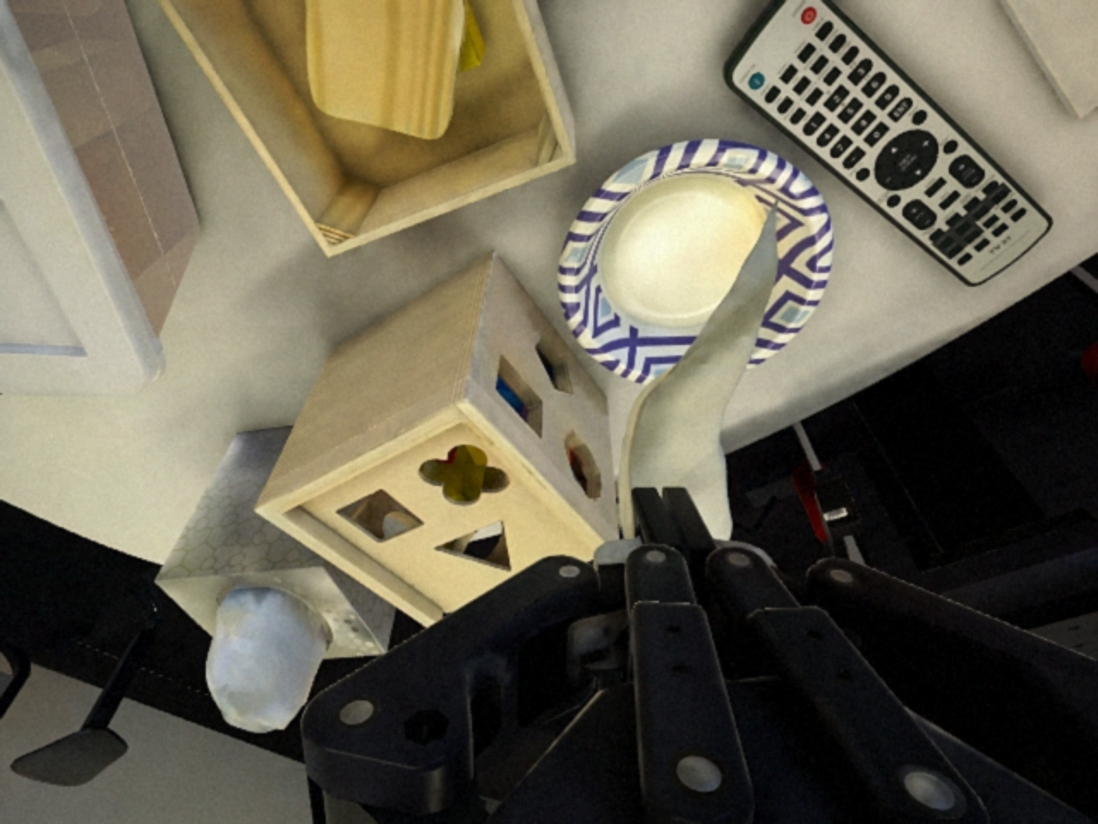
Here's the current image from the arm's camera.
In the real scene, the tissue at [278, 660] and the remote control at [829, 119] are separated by 41 cm, point to point.
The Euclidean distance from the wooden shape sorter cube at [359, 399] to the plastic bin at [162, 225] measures 13 cm.
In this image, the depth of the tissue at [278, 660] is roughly 35 cm.
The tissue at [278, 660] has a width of 6 cm.
